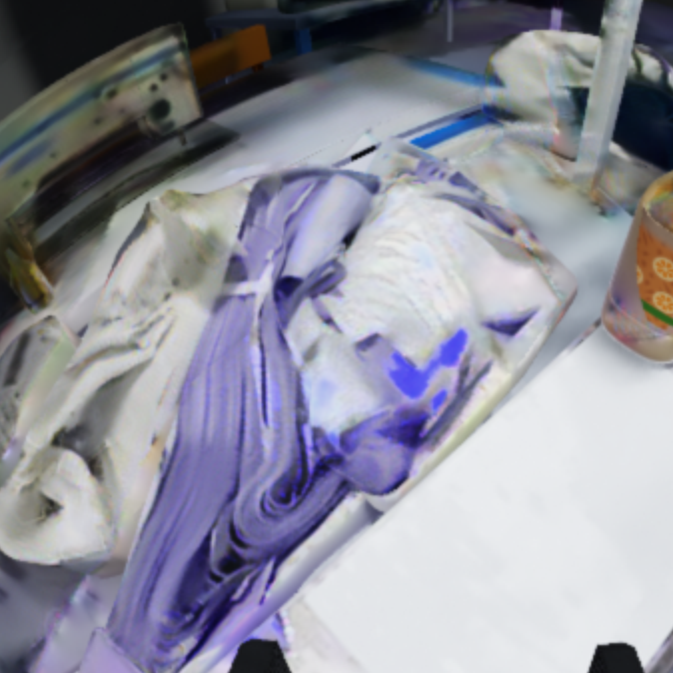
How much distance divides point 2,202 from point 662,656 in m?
0.894

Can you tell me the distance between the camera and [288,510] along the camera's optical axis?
1.033 ft

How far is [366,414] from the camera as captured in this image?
352 mm

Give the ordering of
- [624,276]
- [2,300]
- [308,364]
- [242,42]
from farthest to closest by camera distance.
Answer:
[242,42], [2,300], [308,364], [624,276]

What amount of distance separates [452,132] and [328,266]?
14.52 inches

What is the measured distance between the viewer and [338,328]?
0.413 m

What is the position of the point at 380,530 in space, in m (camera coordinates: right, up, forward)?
(0.027, -0.130, 0.296)

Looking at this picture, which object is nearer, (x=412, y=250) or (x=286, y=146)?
(x=412, y=250)

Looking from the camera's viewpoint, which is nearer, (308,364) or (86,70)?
(308,364)

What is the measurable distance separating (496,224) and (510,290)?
0.357ft

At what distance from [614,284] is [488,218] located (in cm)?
21.0

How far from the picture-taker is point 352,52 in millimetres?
1013

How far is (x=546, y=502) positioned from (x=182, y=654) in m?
0.278

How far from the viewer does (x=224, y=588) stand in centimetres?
28.3

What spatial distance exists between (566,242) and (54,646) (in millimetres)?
704

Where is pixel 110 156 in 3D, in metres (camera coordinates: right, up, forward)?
(-0.491, 0.392, 0.882)

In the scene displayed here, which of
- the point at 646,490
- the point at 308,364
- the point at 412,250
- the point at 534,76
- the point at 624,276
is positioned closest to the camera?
the point at 646,490

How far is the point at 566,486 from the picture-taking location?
11.18 inches

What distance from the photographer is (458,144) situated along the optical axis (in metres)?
0.651

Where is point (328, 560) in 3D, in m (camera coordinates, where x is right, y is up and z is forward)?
(-0.012, -0.174, 0.339)

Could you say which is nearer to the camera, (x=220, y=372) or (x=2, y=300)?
(x=220, y=372)

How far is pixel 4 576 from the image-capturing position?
31.7cm

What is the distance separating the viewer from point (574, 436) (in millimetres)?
307
